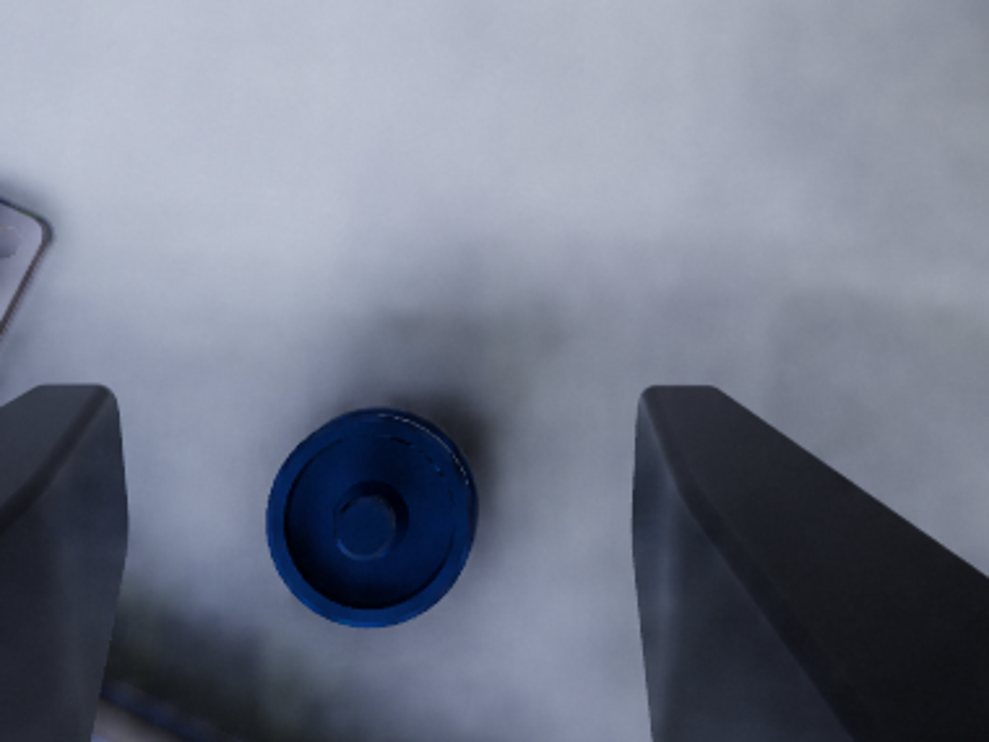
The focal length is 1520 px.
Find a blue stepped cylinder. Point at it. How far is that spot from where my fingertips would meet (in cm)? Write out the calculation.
Where the fingertips would meet: pixel (379, 471), depth ≈ 8.5 cm
Blue stepped cylinder: pixel (389, 472), depth ≈ 9.9 cm
Ahead = object depth − fingertip depth = 9.9 − 8.5 = 1.4 cm
Right of the fingertips ≈ 0.0 cm
Down from the fingertips ≈ 0.3 cm
Straight-line distance = √(ahead² + right² + down²) = √(1.4² + 0.0² + 0.3²) = 1.4 cm
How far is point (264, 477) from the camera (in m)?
0.112
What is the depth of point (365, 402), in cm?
11.3
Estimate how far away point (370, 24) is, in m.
0.117
